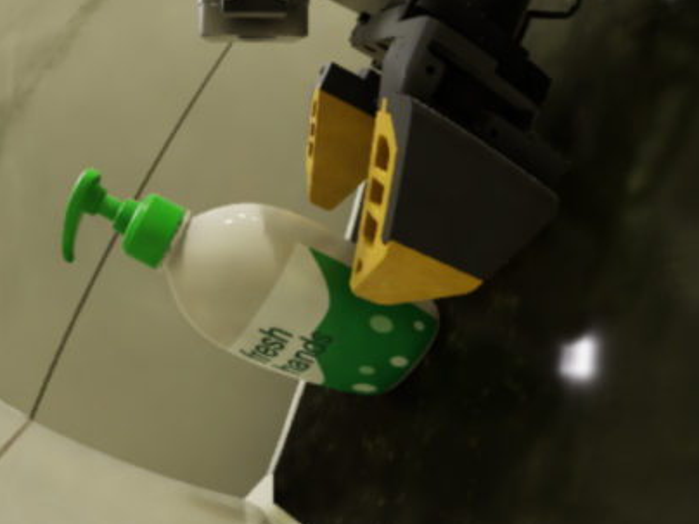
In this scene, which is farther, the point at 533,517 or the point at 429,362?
the point at 429,362

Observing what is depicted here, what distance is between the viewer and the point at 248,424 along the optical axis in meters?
0.26

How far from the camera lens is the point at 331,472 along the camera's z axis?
0.692ft

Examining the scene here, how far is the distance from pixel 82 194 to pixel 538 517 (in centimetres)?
20.4

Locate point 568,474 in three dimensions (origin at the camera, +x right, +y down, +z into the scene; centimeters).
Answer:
(7.4, 7.1, 11.1)

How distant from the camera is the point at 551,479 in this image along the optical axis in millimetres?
115

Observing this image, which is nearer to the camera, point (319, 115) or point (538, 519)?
point (538, 519)

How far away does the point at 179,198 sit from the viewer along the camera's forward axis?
261 mm

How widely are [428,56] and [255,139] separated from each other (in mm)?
240

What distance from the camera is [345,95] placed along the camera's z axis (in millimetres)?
199

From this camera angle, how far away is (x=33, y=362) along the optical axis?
0.19m

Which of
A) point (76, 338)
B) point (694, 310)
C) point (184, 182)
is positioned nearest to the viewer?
point (694, 310)

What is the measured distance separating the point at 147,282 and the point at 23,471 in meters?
0.15

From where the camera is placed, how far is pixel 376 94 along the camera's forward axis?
20.3 cm

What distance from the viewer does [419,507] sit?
0.15 m

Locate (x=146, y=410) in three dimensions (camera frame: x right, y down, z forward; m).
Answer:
(-0.122, 0.098, 0.223)

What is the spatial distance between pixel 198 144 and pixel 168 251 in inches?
6.30
